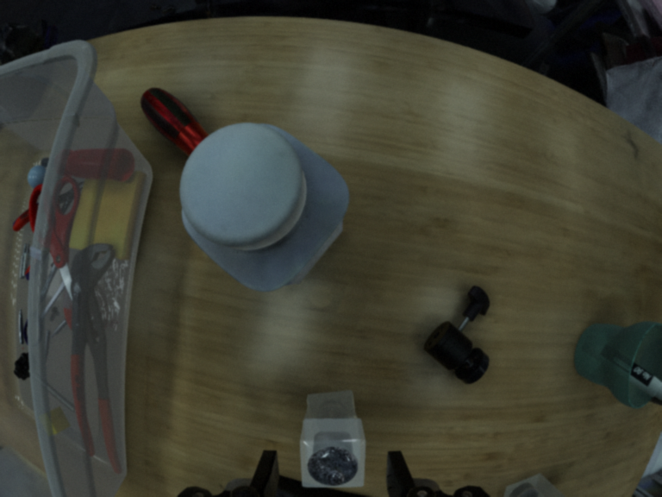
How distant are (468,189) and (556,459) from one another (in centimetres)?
31.2

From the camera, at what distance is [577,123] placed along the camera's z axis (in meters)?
0.243

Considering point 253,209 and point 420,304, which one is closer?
point 253,209

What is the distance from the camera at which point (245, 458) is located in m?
0.221

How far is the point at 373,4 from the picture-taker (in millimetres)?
289

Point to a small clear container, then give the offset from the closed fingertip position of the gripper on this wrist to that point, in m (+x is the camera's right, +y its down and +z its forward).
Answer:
(330, 458), offset (-0.001, -0.001, 0.001)

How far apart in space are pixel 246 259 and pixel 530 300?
0.801ft

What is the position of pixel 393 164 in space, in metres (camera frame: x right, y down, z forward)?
(0.050, -0.068, 0.238)

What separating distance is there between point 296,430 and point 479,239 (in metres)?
0.218

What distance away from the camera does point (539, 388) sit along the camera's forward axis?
224 mm

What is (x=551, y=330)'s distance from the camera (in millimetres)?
228

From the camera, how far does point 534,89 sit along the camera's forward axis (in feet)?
0.805

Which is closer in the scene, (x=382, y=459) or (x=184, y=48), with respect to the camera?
(x=382, y=459)

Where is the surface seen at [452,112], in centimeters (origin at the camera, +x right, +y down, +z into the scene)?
(10.8, -12.1, 24.2)

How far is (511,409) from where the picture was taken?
0.732 ft

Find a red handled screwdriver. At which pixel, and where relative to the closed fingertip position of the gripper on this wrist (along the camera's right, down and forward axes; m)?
(184, 126), offset (-0.116, -0.214, 0.069)

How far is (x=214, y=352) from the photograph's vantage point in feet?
0.747

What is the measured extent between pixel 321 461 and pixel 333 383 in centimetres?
8.4
